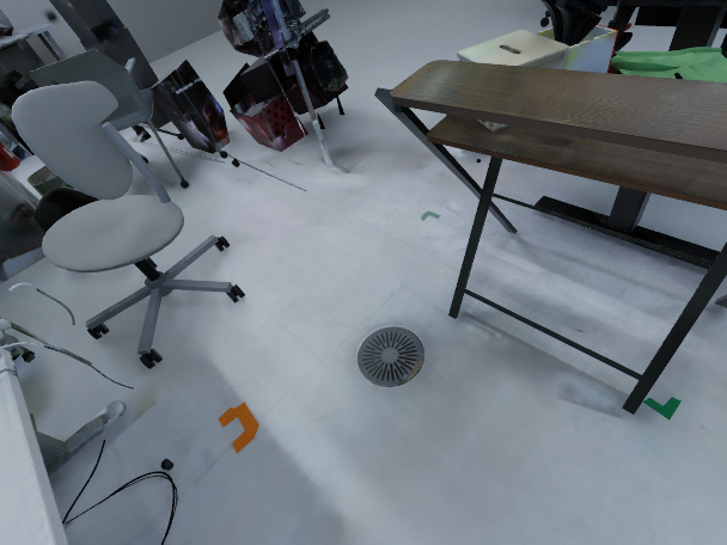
Q: How far is pixel column 260, row 11 from where the picture was taken?
A: Roughly 1.643 m.
Q: I'd like to know the distance between pixel column 0, row 461 and pixel column 134, row 214.
A: Roughly 0.996 m.
Q: How much distance separates the camera from pixel column 72, row 85?
A: Roughly 1.118 m.
Q: What's the distance between pixel column 428, row 71 and pixel column 260, row 11?
A: Roughly 1.372 m.
Q: If I'm looking through this camera, how far away is pixel column 628, row 148?
A: Roughly 0.611 m.
